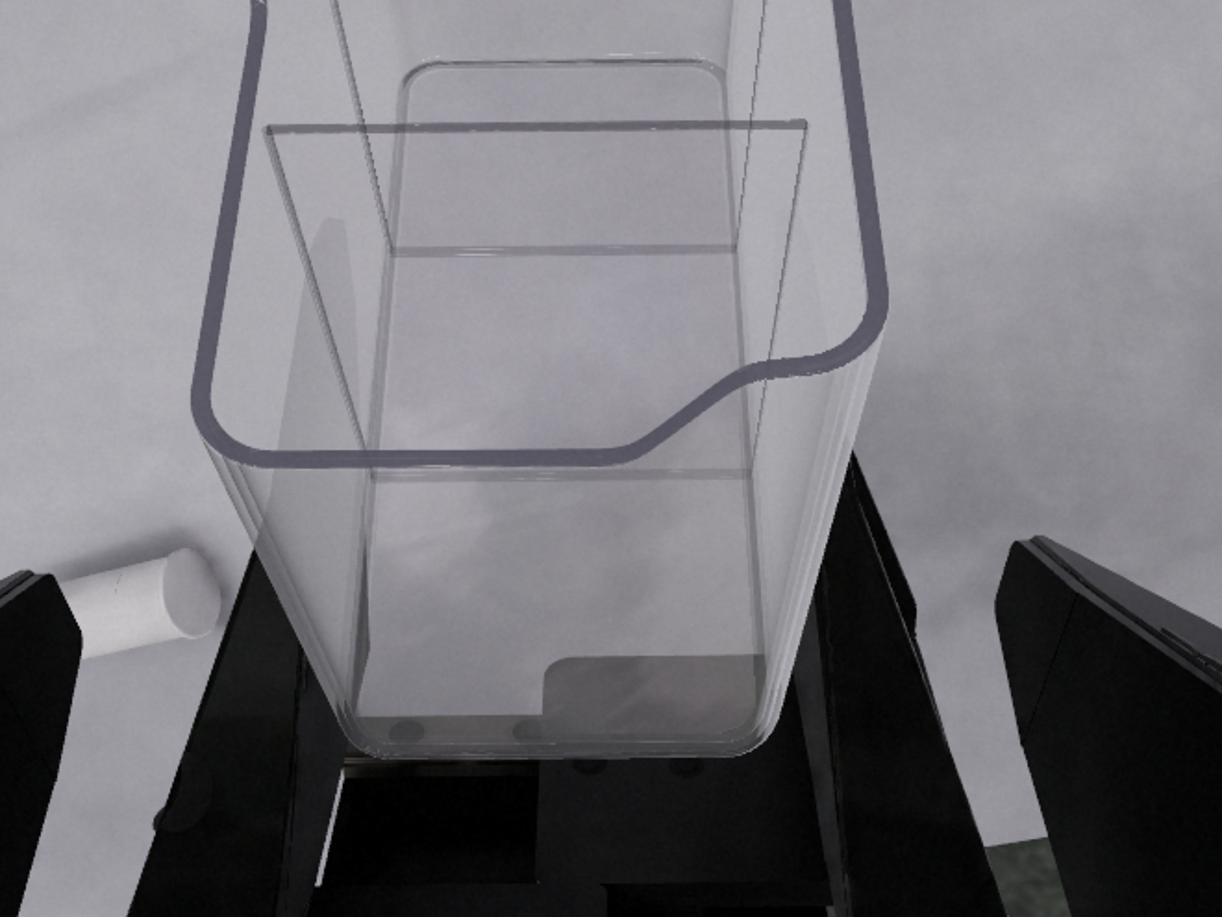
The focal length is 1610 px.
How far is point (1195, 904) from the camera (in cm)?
10.8
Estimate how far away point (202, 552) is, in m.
0.470
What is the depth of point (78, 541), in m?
0.479
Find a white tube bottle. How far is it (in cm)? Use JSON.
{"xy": [187, 606], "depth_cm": 45.7}
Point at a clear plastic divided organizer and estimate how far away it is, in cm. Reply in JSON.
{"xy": [424, 364], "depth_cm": 20.9}
